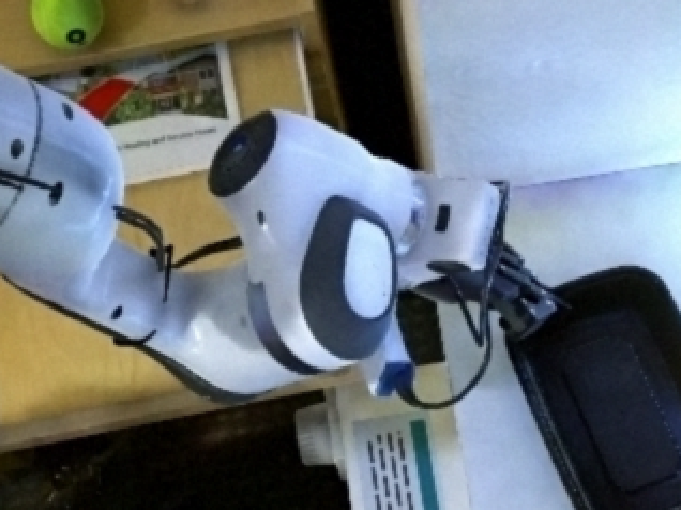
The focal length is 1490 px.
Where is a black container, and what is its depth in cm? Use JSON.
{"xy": [660, 399], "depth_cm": 127.3}
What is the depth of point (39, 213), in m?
0.836
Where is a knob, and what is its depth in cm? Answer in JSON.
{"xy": [315, 433], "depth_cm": 147.2}
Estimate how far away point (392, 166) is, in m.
1.094
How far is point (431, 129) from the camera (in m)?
1.245
